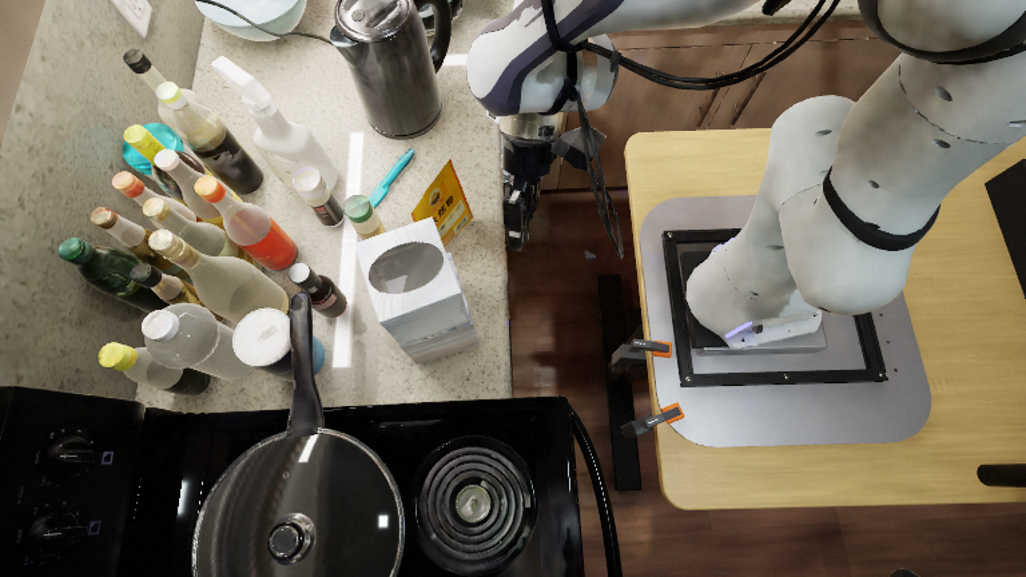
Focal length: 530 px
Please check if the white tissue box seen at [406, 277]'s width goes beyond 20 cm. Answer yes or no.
no

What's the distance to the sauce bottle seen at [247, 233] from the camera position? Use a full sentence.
The range from the camera to the sauce bottle seen at [247, 233] is 80.2 cm.

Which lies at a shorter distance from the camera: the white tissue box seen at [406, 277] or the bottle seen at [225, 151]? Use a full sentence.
Of the two, the white tissue box seen at [406, 277] and the bottle seen at [225, 151], the one nearest the camera is the white tissue box.

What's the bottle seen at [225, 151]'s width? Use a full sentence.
A gripper closing on the bottle seen at [225, 151] needs an opening of about 6.8 cm.

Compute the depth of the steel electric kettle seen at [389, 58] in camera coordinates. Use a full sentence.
In this image, the depth of the steel electric kettle seen at [389, 58] is roughly 84.0 cm.

